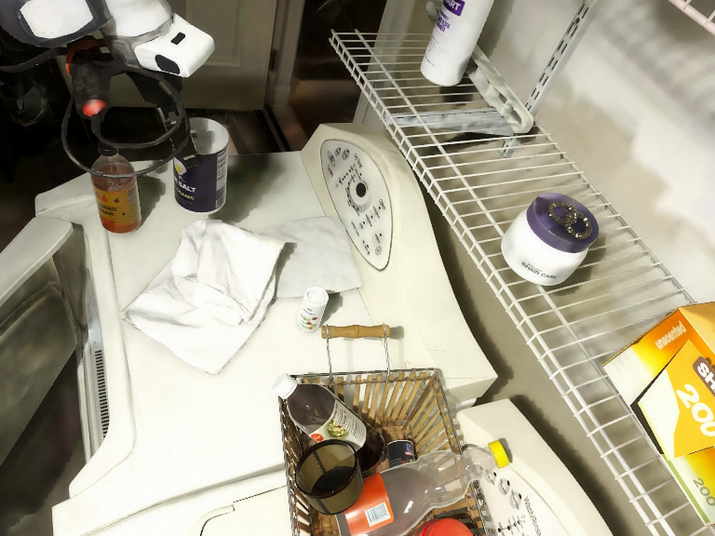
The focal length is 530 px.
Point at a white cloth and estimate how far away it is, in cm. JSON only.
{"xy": [207, 274], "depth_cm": 87.1}
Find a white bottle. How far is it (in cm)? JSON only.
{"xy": [469, 15], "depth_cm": 87.1}
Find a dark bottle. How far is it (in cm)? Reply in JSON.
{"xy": [313, 404], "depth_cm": 72.8}
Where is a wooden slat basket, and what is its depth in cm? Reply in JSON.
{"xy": [331, 330], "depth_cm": 80.1}
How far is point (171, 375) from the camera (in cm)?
83.9
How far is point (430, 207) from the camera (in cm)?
139.5
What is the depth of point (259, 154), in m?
1.199
